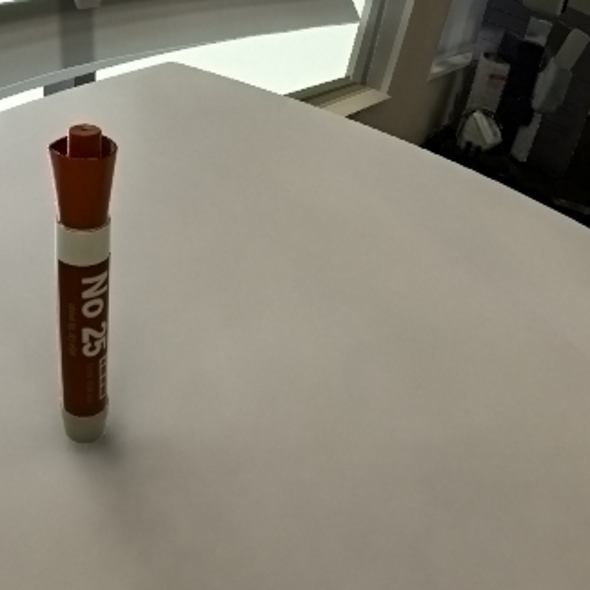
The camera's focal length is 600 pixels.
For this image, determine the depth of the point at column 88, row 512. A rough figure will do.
About 8 in.
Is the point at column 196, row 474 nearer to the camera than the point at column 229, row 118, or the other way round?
That would be the point at column 196, row 474.
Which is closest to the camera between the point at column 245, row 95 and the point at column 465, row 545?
Should be the point at column 465, row 545.
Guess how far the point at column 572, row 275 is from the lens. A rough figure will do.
18 in or so.
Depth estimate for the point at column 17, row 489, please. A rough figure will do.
8 in, roughly.
